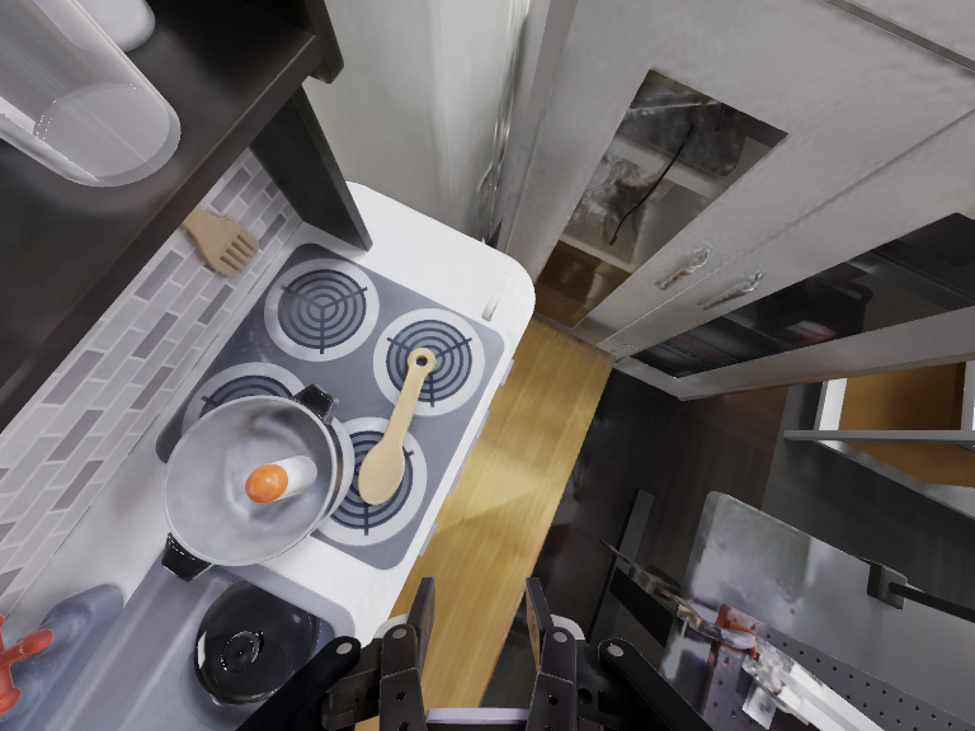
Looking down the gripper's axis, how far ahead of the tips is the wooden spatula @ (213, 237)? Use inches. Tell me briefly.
Roughly 2.7 inches.

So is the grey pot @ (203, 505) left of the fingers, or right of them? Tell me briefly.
For the grey pot @ (203, 505), it's left.

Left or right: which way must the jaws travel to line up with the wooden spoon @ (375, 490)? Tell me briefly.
That's left.

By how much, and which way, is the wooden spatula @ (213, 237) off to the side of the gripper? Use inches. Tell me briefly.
9.0 inches left or so.

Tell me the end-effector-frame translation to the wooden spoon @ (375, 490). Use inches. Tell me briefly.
It's 4.1 inches left, 0.7 inches up and 5.0 inches forward.

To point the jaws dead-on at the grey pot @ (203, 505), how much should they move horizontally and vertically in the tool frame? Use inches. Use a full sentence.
It's 9.1 inches left and 0.6 inches up in the gripper's frame.

